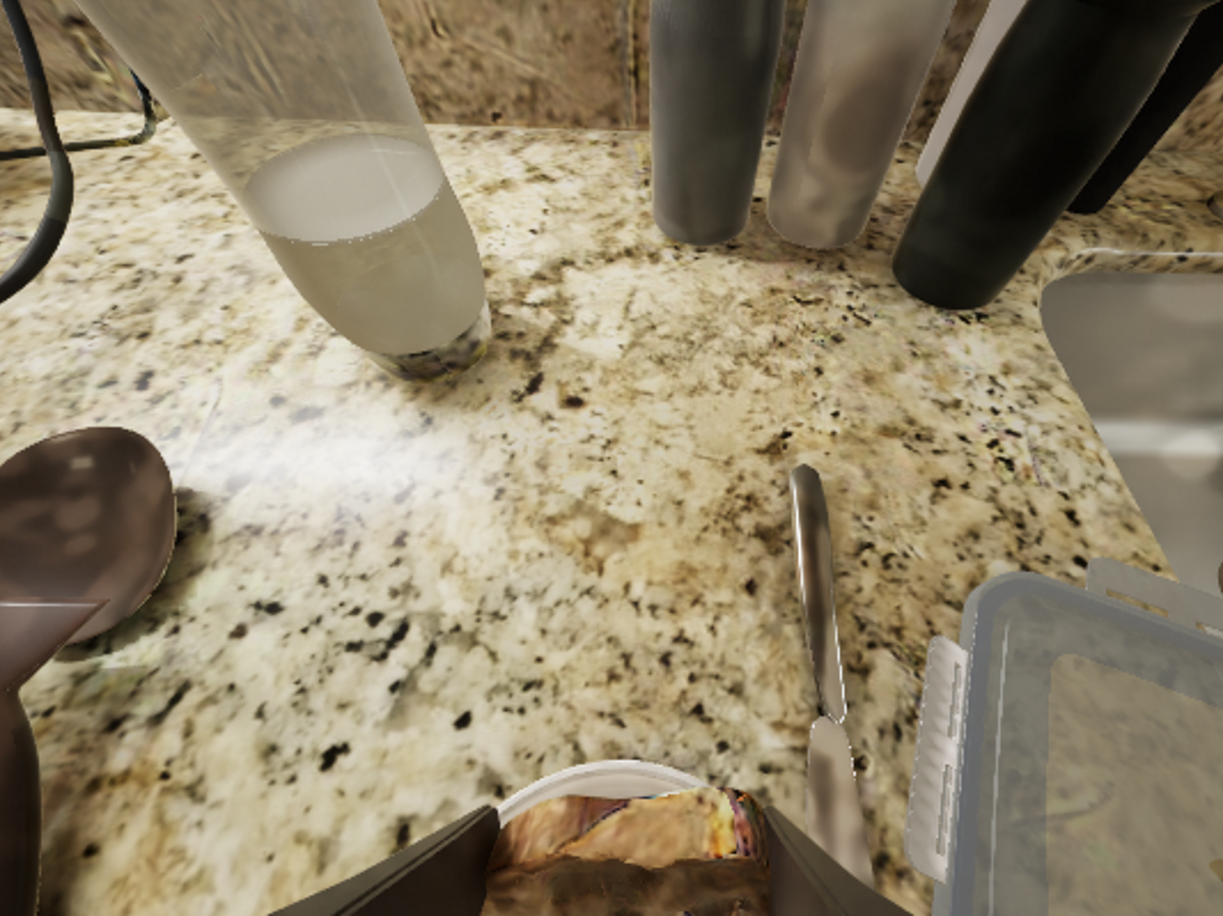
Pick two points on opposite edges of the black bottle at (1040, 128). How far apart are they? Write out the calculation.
Actual span ~ 7.1 cm
Endpoints: (977, 82), (1096, 169)
Apparent span = sqrt((1096 - 977)**2 + (169 - 82)**2) = 147 px
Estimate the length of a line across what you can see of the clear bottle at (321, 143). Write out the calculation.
Actual span ~ 7.5 cm
Endpoints: (241, 206), (405, 79)
Apparent span = sqrt((405 - 241)**2 + (206 - 79)**2) = 207 px
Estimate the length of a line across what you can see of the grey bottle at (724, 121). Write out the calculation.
Actual span ~ 6.8 cm
Endpoints: (649, 121), (766, 121)
Apparent span = 766 - 649 = 117 px
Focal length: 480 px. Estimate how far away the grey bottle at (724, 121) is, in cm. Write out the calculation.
Distance = focal length * actual span / apparent span = 480 * 6.8 / 117 = 27.9 cm
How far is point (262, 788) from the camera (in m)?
0.171
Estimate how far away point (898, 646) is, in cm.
20.4
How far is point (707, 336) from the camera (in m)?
0.291
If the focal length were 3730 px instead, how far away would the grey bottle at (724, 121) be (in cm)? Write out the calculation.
Distance = focal length * actual span / apparent span = 3730 * 6.8 / 117 = 216.8 cm
